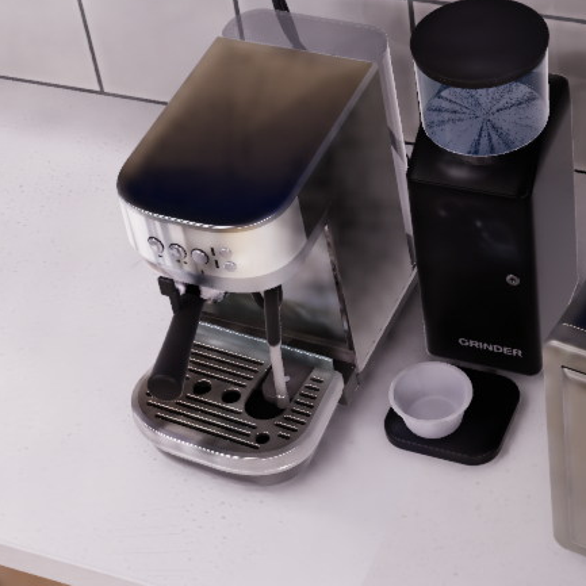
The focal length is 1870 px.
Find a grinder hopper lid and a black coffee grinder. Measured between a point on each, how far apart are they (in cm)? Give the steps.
Grinder hopper lid: pixel (452, 48), depth ≈ 161.2 cm
Black coffee grinder: pixel (486, 276), depth ≈ 171.5 cm
Offset in the image plane ≈ 20.7 cm
Depth offset = 171.5 - 161.2 = 10.3 cm
Total distance = √(offset in the image plane² + depth offset²) = √(20.7² + 10.3²) = 23.1 cm
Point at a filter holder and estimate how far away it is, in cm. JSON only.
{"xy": [184, 332], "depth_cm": 162.7}
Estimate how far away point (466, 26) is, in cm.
163.1
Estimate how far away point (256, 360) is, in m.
1.802
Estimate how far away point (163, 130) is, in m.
1.677
